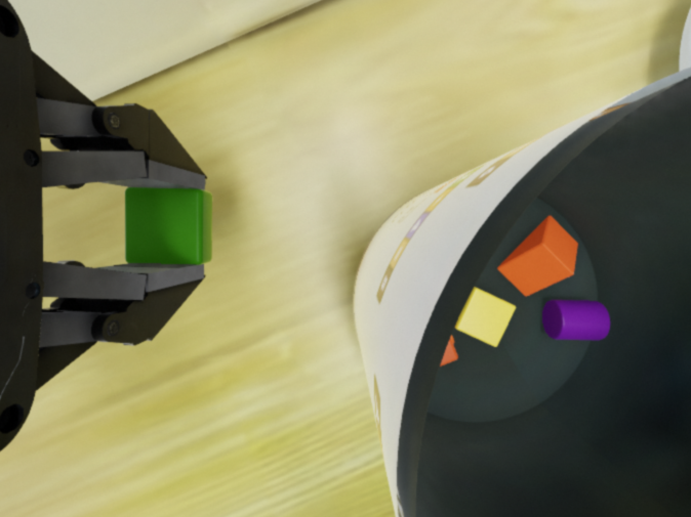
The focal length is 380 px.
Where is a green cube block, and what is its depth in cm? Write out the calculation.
Pixel: (164, 220)
Edges: (168, 188), (168, 263)
Apparent size = 263 - 188 = 75 px
Real size ~ 3.0 cm
Distance = focal length * real size / apparent size = 380 * 3.0 / 75 = 15.2 cm
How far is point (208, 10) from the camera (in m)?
0.21
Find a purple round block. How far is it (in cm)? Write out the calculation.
Pixel: (584, 317)
Edges: (576, 300), (576, 339)
Apparent size = 339 - 300 = 39 px
Real size ~ 2.7 cm
Distance = focal length * real size / apparent size = 380 * 2.7 / 39 = 26.3 cm
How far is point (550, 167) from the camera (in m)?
0.08
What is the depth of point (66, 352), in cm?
10.0
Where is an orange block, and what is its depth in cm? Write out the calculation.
Pixel: (536, 254)
Edges: (517, 288), (570, 235)
Apparent size = sqrt((570 - 517)**2 + (288 - 235)**2) = 75 px
Real size ~ 5.5 cm
Distance = focal length * real size / apparent size = 380 * 5.5 / 75 = 27.9 cm
